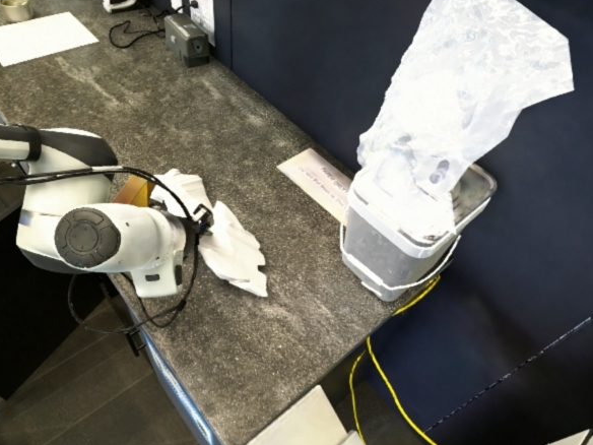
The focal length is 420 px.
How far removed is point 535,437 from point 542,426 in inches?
2.36

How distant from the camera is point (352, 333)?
2.702 feet

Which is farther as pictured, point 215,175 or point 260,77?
point 260,77

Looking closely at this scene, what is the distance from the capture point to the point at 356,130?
1024 millimetres

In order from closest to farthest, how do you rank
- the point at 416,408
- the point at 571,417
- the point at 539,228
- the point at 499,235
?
the point at 539,228 < the point at 499,235 < the point at 571,417 < the point at 416,408

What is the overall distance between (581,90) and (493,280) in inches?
17.27

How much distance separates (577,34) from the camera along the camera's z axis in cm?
58.7

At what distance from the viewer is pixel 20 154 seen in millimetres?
487

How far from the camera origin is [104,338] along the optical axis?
1.63 m

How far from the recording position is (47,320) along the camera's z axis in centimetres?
144.9

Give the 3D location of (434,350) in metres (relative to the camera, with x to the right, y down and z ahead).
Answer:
(0.395, 0.366, 1.202)

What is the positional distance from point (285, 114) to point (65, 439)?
1.28 m

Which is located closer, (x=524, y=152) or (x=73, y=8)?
(x=524, y=152)

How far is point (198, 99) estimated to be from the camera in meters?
1.23

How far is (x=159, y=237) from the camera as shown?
22.32 inches

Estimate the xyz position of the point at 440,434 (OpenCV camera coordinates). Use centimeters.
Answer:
(47.9, 70.5, 139.6)

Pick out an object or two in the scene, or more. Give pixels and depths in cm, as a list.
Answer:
- white paper sheet (17,47): 128.9 cm
- white crumpled paper (229,239): 83.5 cm
- paper notice (297,168): 109.4 cm
- plastic bag (444,87): 64.9 cm
- clear bucket (404,256): 73.0 cm

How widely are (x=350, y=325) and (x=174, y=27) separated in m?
1.04
